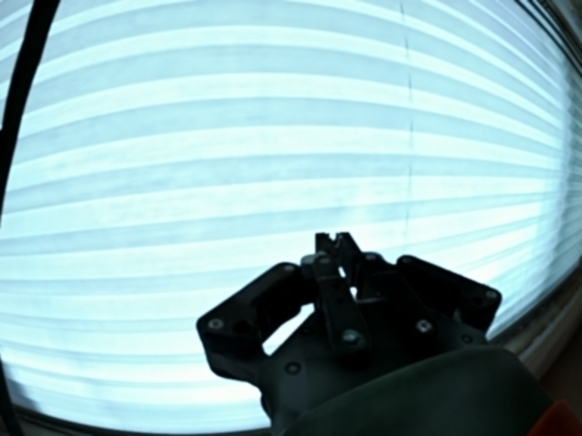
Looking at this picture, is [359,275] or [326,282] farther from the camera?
[359,275]

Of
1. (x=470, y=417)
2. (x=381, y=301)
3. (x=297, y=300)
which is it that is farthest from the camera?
(x=297, y=300)

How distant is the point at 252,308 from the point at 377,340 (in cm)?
4.6

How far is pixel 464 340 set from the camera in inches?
2.65

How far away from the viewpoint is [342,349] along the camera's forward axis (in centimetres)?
6.6

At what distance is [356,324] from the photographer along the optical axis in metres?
0.074

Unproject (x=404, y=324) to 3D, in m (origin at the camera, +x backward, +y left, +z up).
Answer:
(-0.073, -0.037, -0.035)

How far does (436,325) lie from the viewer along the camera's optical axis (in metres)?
0.069

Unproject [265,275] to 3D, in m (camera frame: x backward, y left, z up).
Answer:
(-0.111, 0.011, -0.026)

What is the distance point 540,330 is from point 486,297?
1.604 feet

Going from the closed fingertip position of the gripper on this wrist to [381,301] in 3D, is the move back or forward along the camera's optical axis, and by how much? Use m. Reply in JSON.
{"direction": "back", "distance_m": 0.077}

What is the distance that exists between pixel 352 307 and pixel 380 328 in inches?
0.51

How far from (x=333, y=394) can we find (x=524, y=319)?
56.6 cm

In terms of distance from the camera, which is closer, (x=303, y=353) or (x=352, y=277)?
(x=303, y=353)

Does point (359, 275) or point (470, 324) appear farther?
point (359, 275)

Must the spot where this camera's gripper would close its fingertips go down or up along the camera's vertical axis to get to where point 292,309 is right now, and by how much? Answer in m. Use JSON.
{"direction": "down", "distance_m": 0.027}

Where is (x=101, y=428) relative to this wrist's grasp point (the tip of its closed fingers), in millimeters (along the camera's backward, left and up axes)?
(-11, 267, -248)

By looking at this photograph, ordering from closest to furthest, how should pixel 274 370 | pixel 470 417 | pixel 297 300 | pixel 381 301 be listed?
pixel 470 417 < pixel 274 370 < pixel 381 301 < pixel 297 300

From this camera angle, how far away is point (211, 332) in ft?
0.252

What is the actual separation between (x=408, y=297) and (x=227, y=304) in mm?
68

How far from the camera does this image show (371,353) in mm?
70

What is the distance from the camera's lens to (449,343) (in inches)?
2.67

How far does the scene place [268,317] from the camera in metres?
0.103

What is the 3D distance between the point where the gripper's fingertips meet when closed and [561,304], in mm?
642

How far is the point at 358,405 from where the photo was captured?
35mm

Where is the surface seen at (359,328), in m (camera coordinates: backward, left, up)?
(-0.073, -0.021, -0.034)

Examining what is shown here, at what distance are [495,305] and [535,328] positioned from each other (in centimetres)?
47.1
